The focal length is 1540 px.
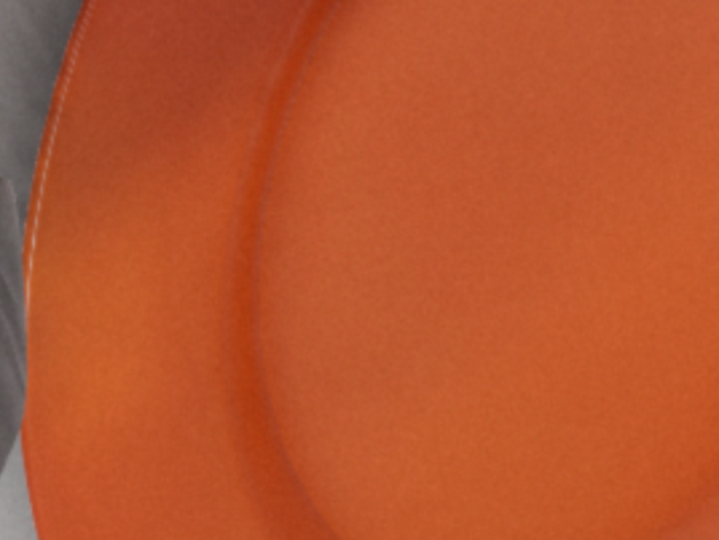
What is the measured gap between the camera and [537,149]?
0.939 feet

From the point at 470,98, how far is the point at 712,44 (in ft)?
0.209

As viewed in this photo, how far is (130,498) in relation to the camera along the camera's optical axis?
236 mm

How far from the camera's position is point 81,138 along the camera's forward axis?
211 mm

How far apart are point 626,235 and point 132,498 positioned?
4.75 inches

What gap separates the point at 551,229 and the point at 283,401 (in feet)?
0.212

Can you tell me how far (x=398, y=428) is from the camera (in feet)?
0.934

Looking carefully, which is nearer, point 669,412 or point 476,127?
point 476,127

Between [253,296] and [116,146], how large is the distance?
0.155 ft

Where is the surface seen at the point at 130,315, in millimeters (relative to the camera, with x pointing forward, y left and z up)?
(227, 34, -7)

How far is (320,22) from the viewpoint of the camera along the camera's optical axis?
0.246m

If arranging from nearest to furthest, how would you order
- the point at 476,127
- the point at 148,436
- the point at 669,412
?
the point at 148,436 → the point at 476,127 → the point at 669,412

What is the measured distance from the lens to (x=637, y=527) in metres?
0.335

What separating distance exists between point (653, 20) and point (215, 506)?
126 mm

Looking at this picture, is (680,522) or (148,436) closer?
(148,436)

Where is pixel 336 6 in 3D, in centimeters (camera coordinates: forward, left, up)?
(25.0, 0.4, 4.3)

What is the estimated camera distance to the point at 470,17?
0.268m

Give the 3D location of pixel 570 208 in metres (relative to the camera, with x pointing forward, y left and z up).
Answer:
(0.296, -0.041, 0.012)

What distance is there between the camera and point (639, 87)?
29.8cm

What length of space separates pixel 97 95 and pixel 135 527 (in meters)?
0.069

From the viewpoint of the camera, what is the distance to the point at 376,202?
10.50 inches

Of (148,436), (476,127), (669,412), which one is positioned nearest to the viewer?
(148,436)
